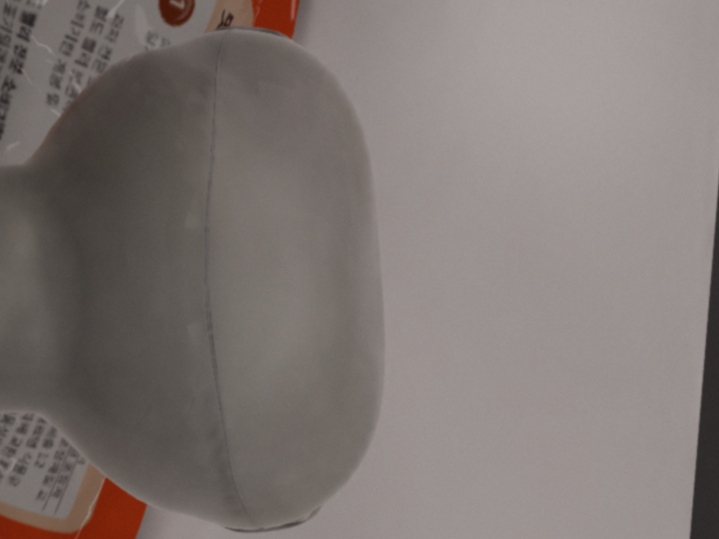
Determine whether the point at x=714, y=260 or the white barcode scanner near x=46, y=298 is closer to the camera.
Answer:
That would be the white barcode scanner near x=46, y=298.
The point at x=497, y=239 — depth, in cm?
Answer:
I'd say 41.1 centimeters.
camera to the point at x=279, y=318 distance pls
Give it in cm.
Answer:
I'd estimate 16.5 centimeters.
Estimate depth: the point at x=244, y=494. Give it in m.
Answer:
That's 0.180 meters.
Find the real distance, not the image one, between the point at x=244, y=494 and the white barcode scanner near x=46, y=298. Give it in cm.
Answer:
Best guess: 3.2 centimeters.
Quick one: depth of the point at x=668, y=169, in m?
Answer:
It's about 0.438 meters away.
